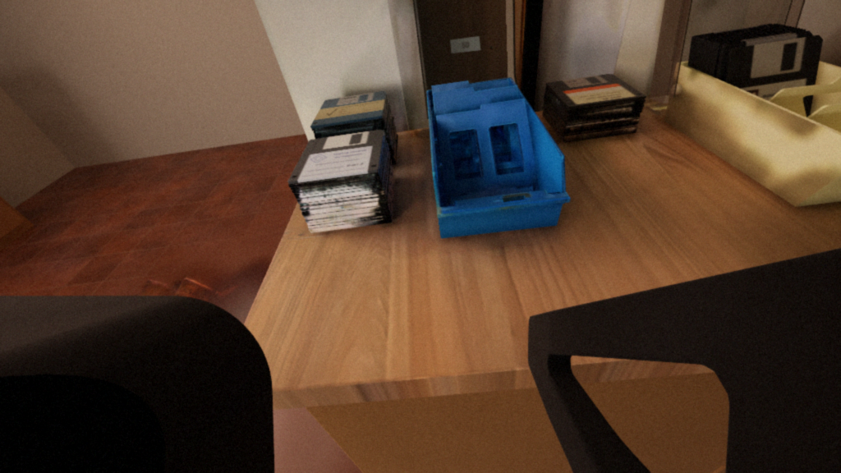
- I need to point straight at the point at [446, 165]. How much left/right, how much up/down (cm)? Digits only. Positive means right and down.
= [+4.2, -9.3]
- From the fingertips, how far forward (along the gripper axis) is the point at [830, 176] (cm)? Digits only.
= 17.7
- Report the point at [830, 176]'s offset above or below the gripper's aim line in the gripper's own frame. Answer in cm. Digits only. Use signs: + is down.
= -7.0
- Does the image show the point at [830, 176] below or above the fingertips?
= above
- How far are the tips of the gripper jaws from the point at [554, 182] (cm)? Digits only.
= 26.3
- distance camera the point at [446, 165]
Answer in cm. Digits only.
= 36.6
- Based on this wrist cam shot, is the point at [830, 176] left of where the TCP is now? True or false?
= false
